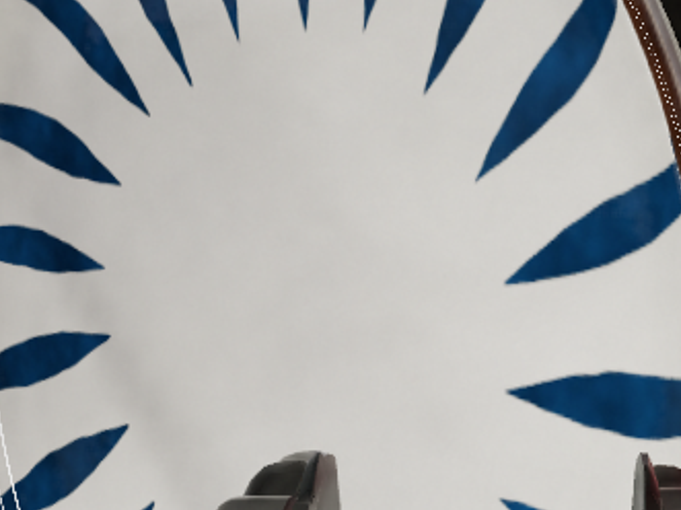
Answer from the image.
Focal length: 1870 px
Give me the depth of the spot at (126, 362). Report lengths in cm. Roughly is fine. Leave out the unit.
34
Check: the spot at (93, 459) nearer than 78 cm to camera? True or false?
True
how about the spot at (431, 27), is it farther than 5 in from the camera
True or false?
True
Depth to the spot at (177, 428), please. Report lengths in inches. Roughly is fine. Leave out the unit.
13
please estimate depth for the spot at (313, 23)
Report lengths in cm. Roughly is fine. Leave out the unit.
29
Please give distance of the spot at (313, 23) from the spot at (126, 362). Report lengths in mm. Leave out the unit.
82
